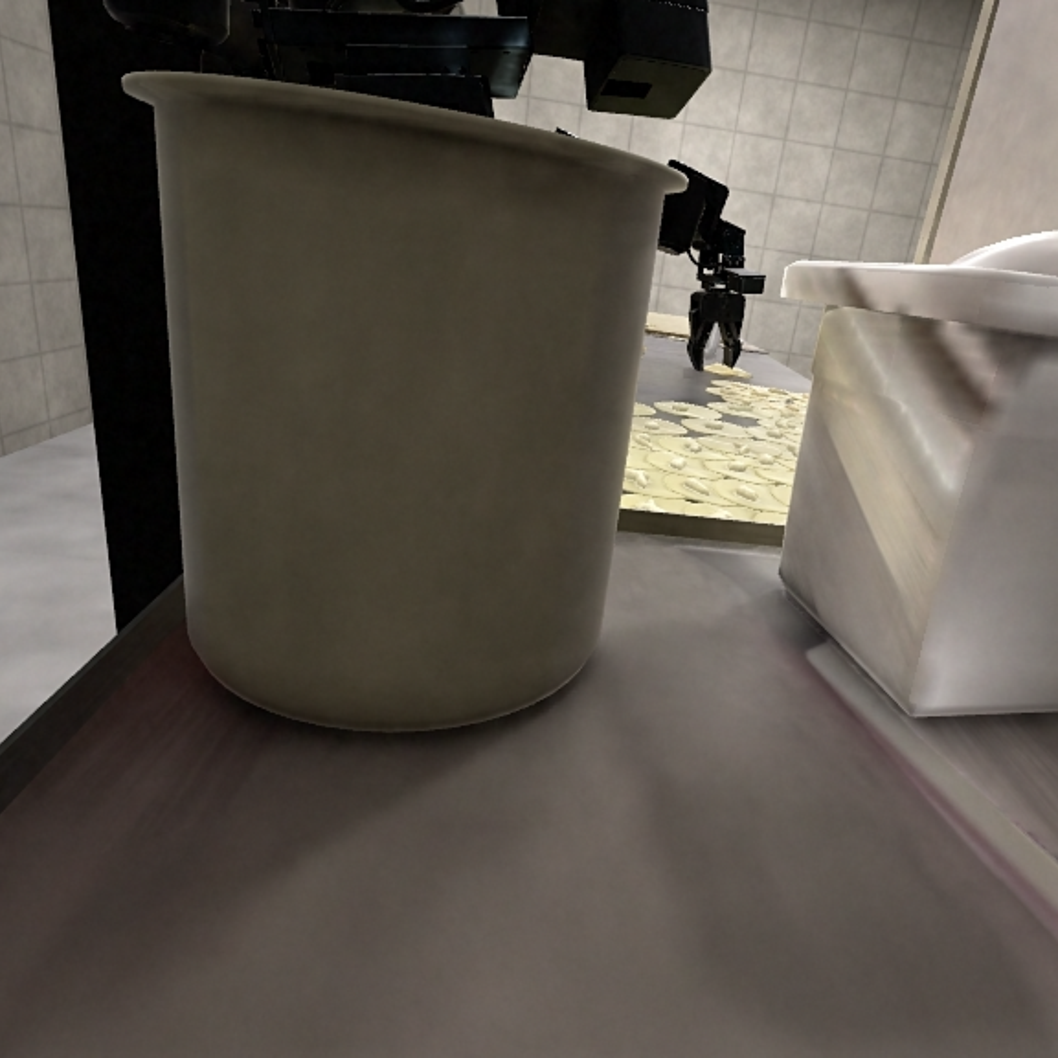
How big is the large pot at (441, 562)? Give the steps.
True span: about 20.0 cm
Edge pixels: (291, 717), (410, 102)
Span in the image = sqrt((410 - 291)^2 + (717 - 102)^2) = 626 px
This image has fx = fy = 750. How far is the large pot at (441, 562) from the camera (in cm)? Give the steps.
Distance = focal length * true span / span in the image = 750 * 20.0 / 626 = 24.0 cm
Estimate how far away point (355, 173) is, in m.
0.204
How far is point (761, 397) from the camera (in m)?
1.115
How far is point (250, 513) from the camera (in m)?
0.245
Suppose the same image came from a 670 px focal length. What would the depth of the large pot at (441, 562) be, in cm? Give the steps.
Distance = focal length * true span / span in the image = 670 * 20.0 / 626 = 21.4 cm
